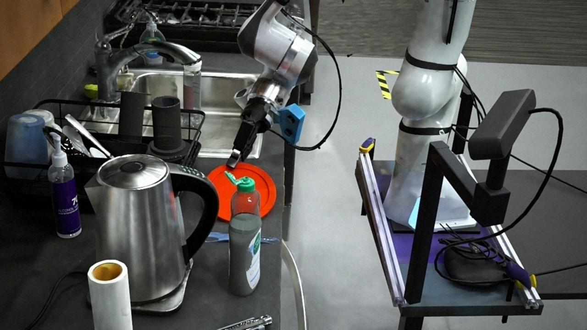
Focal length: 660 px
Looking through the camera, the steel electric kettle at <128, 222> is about 3.4 feet away.
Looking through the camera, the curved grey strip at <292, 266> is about 4.6 feet away.
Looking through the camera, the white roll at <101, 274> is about 3.0 feet away.
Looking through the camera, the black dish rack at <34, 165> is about 4.3 feet away.
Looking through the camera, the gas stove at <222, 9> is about 7.8 feet away.
